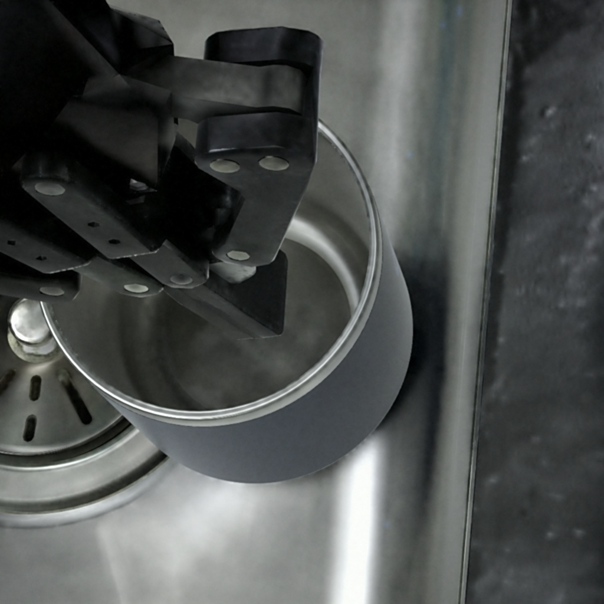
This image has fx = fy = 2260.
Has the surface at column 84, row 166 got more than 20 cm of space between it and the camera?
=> yep
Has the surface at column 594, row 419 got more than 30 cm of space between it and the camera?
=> yep
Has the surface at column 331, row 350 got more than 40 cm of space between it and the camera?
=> yep
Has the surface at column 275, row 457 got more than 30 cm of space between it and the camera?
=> yep
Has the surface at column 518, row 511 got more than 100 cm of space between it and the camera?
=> nope
